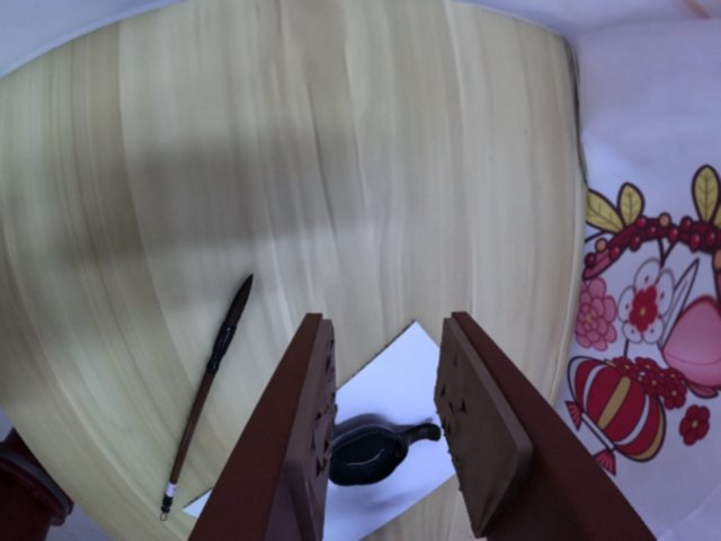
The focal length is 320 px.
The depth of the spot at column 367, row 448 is 9.5 inches.
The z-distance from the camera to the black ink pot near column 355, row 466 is 9.6 inches.
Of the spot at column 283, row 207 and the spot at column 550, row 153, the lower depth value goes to the spot at column 283, row 207.
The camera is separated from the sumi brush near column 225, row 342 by 7.1 inches.
